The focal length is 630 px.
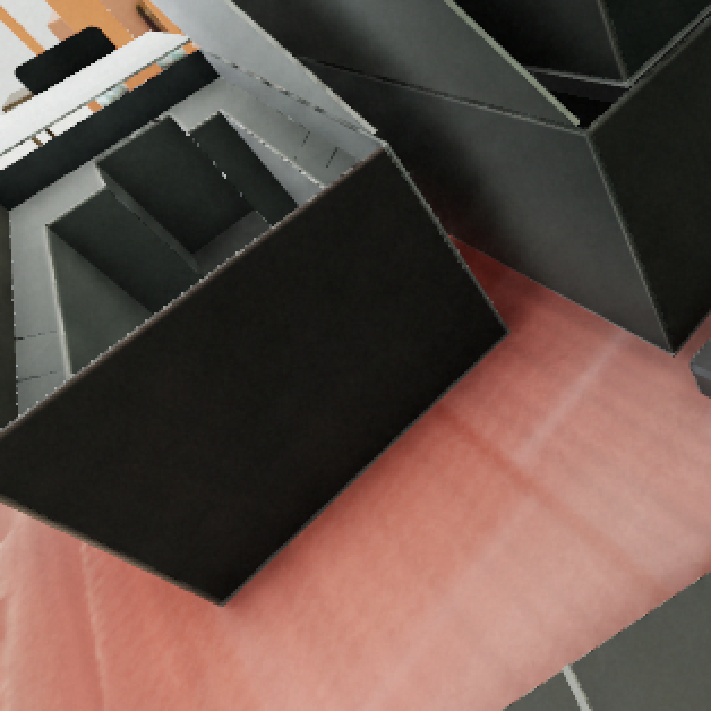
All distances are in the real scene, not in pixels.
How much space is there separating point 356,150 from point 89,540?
0.098 meters

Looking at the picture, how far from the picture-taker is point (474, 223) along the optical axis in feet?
0.604

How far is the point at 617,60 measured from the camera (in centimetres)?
9.5

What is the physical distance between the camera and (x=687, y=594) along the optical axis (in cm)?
9.5

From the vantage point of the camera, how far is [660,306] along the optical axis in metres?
0.127

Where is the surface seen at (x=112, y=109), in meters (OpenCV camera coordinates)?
(-0.087, -0.101, 0.275)

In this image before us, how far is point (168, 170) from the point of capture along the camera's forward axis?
28.8 centimetres

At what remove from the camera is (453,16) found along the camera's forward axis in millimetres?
101

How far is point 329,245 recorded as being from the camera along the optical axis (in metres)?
0.140

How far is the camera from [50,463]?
5.62 inches

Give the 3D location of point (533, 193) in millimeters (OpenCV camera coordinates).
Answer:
(41, -37, 133)

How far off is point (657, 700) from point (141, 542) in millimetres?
108

